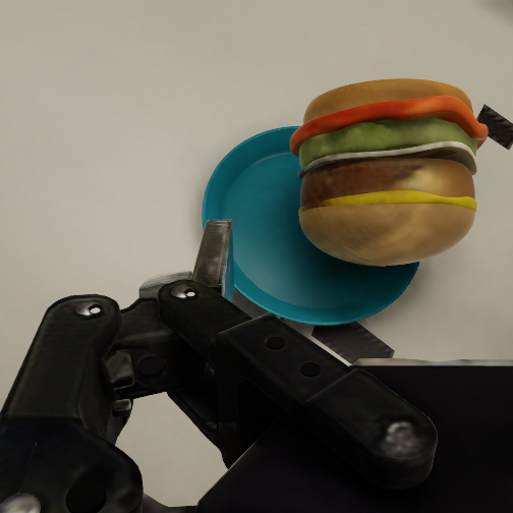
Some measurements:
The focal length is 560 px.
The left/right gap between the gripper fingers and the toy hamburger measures 20 millimetres right.
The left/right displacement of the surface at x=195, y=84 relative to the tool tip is 67 millimetres left.
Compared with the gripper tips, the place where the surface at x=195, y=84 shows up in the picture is higher.
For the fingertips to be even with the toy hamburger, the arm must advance 31 millimetres.
